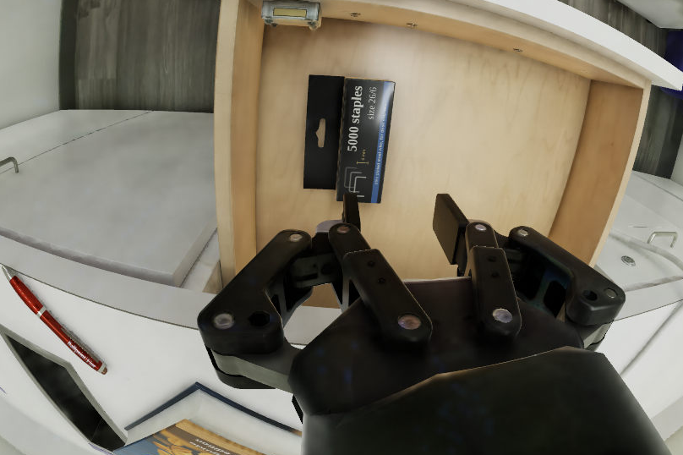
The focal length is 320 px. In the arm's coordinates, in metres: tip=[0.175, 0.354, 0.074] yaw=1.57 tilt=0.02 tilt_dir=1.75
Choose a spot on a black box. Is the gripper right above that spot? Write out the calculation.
Black box: at (359, 167)
Going straight down, the gripper lands at: (373, 154)
Gap right in the picture ≈ -0.012 m
Gap up in the picture ≈ -0.012 m
Picture right, in the arm's axes = (cos(yaw), sin(yaw)) = (cos(1.57), sin(1.57)) = (0.001, 1.000)
Picture up, in the arm's axes = (-sin(yaw), cos(yaw)) = (-1.000, 0.001)
Move = gap right × picture right + gap up × picture up = -0.012 × (0.001, 1.000) + (-0.012) × (-1.000, 0.001) = (0.012, -0.012) m
Goal = tip + move = (0.175, 0.354) + (0.012, -0.012) = (0.187, 0.342) m
Distance to move = √(0.012² + (-0.012)²) = 0.017 m
Lined up (within 0.02 m)? 0.017 < 0.02, so yes
